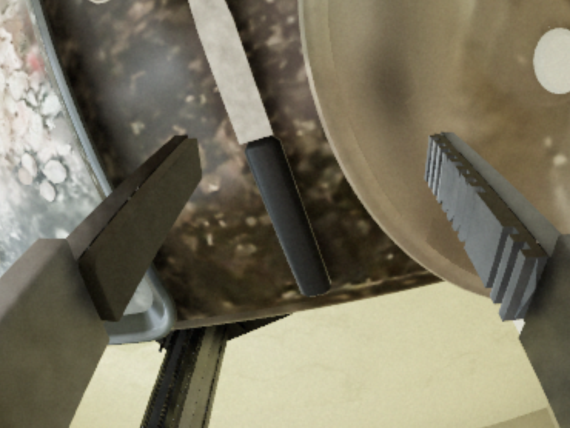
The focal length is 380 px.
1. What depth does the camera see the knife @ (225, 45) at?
16.5 centimetres.
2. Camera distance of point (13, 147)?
19.7 centimetres.
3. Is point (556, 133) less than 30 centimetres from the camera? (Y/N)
Y.
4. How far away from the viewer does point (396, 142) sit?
13.1 centimetres.
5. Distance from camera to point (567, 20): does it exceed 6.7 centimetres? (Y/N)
Y.
